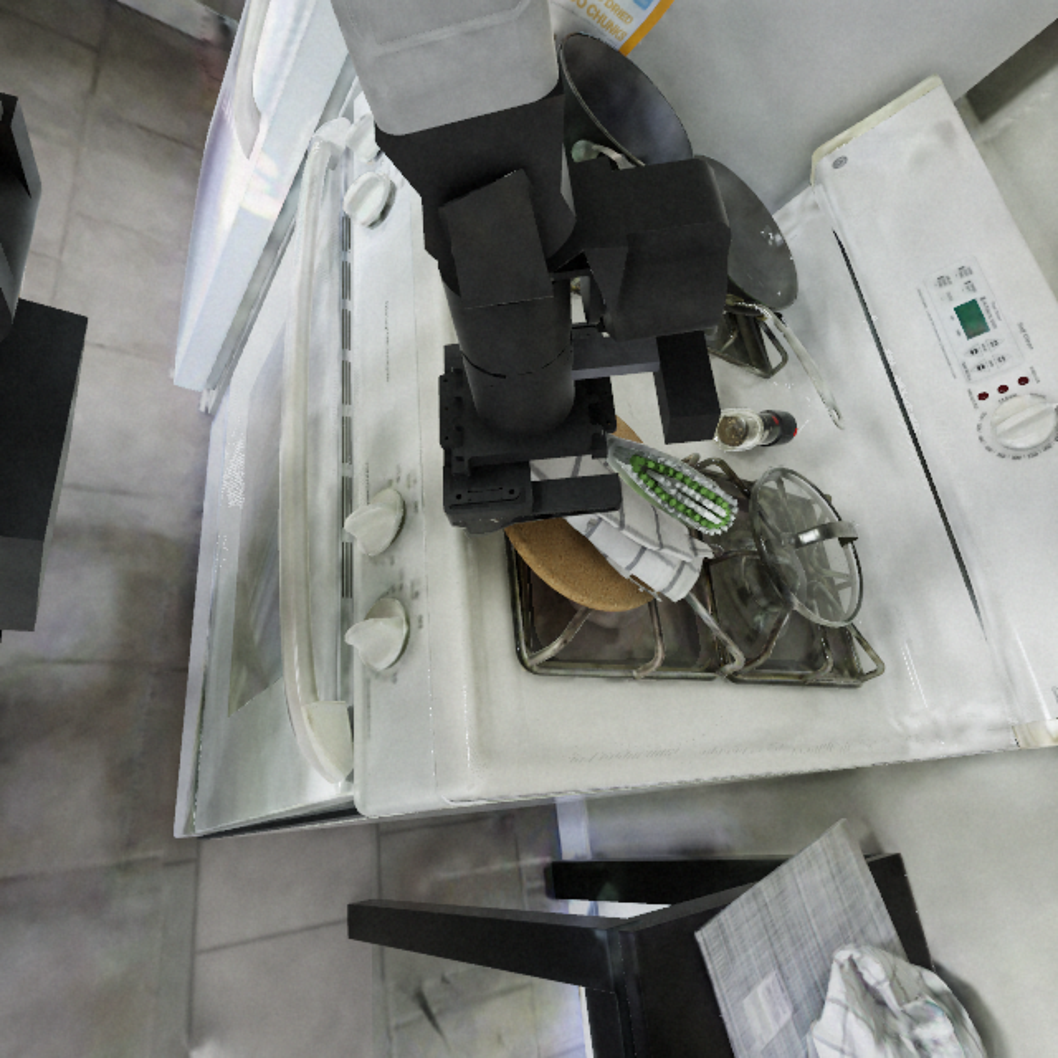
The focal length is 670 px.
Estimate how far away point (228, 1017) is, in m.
1.02
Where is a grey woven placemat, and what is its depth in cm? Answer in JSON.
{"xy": [805, 915], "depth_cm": 75.2}
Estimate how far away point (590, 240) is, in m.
0.26
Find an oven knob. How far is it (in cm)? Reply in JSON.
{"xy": [1017, 425], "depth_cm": 64.7}
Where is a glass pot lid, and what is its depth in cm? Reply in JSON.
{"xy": [789, 524], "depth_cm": 63.6}
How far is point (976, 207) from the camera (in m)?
0.74
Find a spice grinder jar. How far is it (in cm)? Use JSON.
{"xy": [761, 430], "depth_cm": 70.5}
